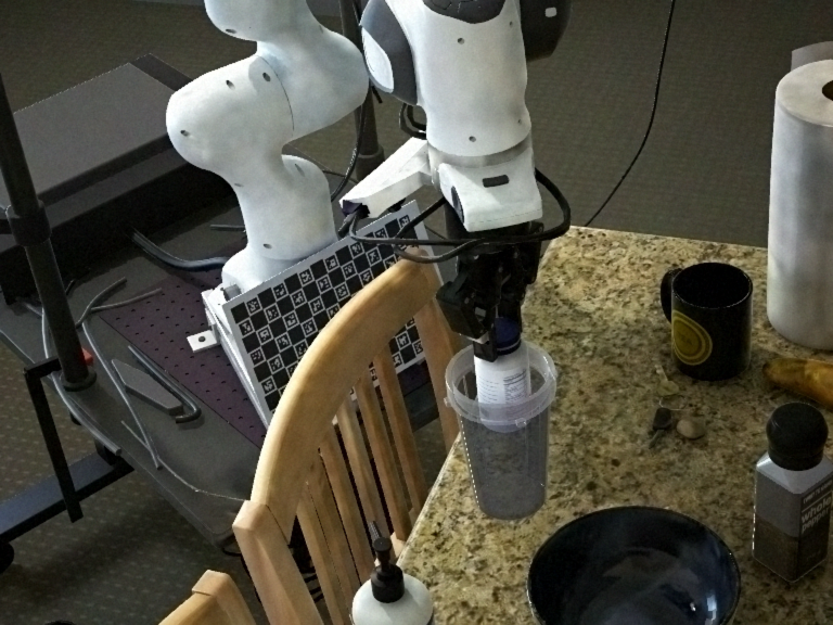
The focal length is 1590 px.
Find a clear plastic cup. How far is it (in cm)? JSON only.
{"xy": [513, 458], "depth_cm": 149.0}
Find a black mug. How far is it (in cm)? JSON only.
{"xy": [702, 323], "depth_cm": 163.9}
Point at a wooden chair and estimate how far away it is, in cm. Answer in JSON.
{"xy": [271, 495], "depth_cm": 152.1}
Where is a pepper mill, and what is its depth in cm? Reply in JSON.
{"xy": [779, 506], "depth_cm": 140.7}
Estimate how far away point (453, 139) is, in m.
1.286
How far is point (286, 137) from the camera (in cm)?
186.5
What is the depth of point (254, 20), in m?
1.762
